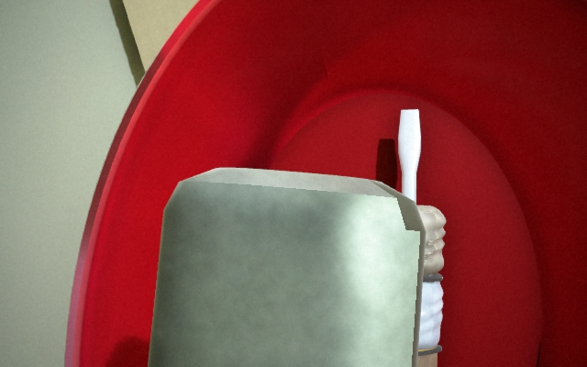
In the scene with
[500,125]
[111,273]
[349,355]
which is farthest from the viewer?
[500,125]

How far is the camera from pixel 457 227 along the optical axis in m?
0.225

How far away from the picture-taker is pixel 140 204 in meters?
0.172

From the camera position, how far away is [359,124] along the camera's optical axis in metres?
0.235

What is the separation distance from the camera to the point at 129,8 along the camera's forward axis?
0.261 metres

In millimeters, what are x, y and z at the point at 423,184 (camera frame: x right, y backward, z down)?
(54, -229, 1)

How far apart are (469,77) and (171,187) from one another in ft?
0.381

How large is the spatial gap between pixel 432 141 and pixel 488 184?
2.9 centimetres

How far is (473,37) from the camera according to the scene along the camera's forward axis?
185 millimetres

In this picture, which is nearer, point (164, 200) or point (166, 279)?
point (166, 279)

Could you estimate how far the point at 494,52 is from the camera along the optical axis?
18.4 cm

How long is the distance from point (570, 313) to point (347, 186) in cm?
15.1

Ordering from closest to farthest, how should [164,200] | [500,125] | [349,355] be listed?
[349,355]
[164,200]
[500,125]

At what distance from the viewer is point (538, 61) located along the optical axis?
0.557 ft

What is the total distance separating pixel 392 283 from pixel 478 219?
15.1cm

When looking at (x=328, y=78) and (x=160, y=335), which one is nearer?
(x=160, y=335)

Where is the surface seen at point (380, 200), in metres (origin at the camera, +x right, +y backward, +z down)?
(0.014, -0.087, 0.003)

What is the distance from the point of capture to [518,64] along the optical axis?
179 millimetres

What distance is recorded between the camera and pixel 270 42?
0.618ft

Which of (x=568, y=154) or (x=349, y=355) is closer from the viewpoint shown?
(x=349, y=355)

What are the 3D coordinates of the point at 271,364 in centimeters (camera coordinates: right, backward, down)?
(-0.3, -8.2, 2.7)

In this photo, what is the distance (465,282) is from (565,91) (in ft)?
0.291

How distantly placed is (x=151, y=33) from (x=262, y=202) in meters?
0.198
